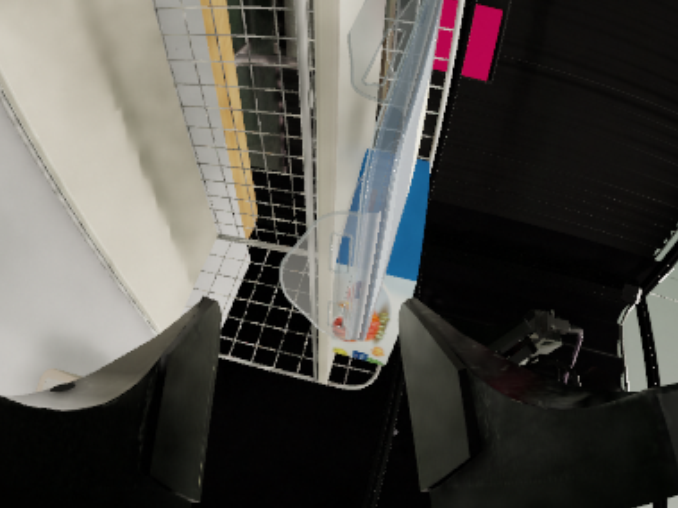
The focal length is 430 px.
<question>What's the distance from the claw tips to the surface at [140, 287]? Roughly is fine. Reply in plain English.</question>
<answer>That's about 0.28 m.</answer>
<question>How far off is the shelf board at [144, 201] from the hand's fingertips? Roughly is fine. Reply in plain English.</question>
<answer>Estimated at 0.27 m.</answer>
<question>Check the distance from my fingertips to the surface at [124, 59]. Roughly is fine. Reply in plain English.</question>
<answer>That's about 0.25 m.</answer>
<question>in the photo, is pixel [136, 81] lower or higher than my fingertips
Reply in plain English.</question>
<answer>In the photo, pixel [136, 81] appears higher than the fingertips.</answer>
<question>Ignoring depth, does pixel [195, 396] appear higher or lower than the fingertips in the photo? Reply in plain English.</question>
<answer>Pixel [195, 396] is lower in the photo.</answer>
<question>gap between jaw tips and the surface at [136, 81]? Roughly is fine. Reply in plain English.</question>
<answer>0.26 m, roughly.</answer>
